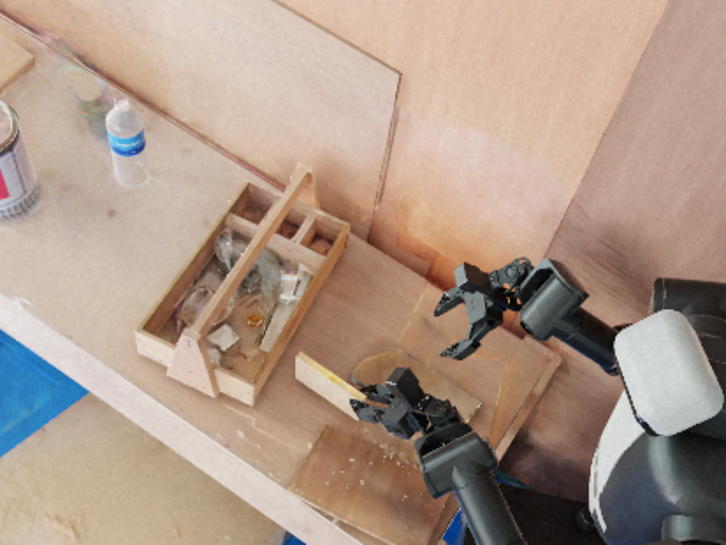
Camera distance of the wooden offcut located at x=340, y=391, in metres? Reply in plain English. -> Close to 1.81 meters.
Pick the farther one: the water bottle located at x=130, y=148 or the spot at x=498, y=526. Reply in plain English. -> Looks like the water bottle located at x=130, y=148.
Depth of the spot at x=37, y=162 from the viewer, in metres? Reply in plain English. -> Looks like 2.17 meters.
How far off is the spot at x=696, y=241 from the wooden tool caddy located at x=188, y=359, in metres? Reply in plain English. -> Close to 1.00 meters.
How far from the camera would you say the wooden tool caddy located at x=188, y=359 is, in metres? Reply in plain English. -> That's 1.79 meters.
